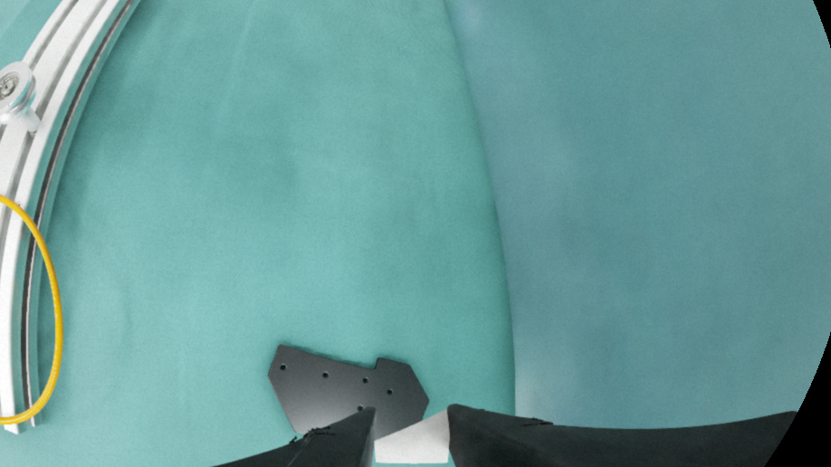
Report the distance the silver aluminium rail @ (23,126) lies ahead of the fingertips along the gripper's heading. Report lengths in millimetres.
approximately 28 mm
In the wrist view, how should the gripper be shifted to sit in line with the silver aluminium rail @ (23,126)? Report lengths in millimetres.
left 216 mm and up 103 mm
